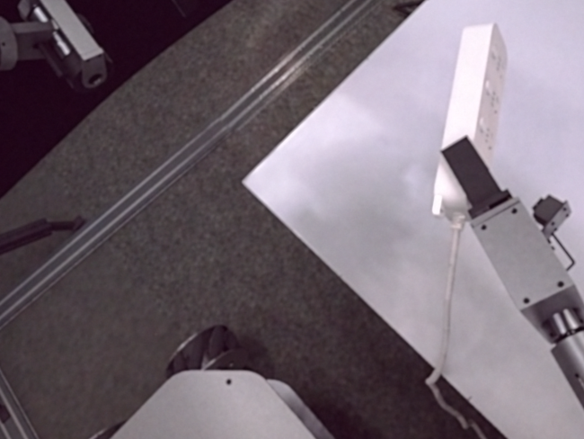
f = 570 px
distance from the white power strip seen at (x=483, y=66) to the white power cord seen at (x=447, y=300): 0.23 m.
the spot at pixel (x=322, y=377)–the spot at pixel (x=60, y=412) distance: 0.70 m.
measured distance the spot at pixel (x=16, y=78) to the spot at pixel (x=296, y=288): 1.02 m.
the white power cord seen at (x=447, y=300) z-depth: 0.56 m.
depth at the white power strip seen at (x=483, y=66): 0.56 m.
the spot at pixel (x=200, y=365) distance to camera: 1.21 m.
d(the spot at pixel (x=90, y=171), the spot at pixel (x=200, y=365)): 0.82 m.
